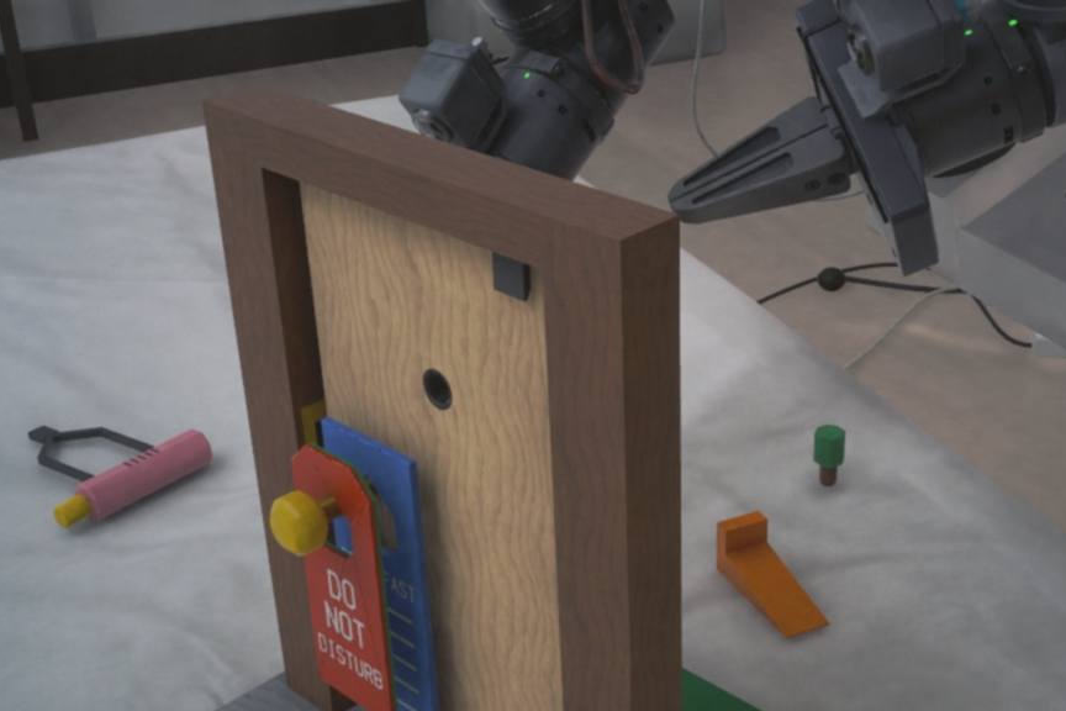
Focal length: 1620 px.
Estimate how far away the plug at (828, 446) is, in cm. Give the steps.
True size ≈ 3.7 cm
Edges: (827, 486), (830, 424)
Apparent size = √((830 − 827)² + (486 − 424)²) = 62 px
Depth = focal length × true size ÷ apparent size = 1620 × 3.7 ÷ 62 = 96.7 cm
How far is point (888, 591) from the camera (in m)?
0.856
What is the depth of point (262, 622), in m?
0.843
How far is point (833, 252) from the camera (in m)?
2.298
